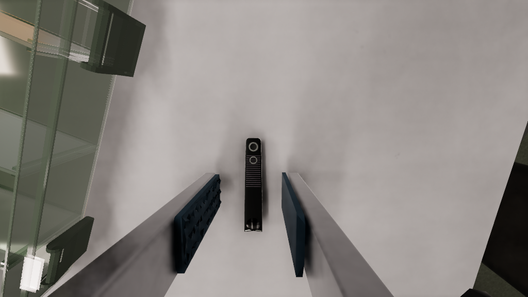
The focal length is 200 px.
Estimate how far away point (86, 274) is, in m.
0.04
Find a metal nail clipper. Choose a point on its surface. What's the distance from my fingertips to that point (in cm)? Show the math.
Where the fingertips would meet: at (251, 190), depth ≈ 11.3 cm
Metal nail clipper: at (256, 187), depth ≈ 11.5 cm
Ahead = object depth − fingertip depth = 11.5 − 11.3 = 0.2 cm
Right of the fingertips ≈ 0.3 cm
Down from the fingertips ≈ -0.1 cm
Straight-line distance = √(ahead² + right² + down²) = √(0.2² + 0.3² + (-0.1)²) = 0.4 cm
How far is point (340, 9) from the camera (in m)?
0.10
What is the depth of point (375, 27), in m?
0.10
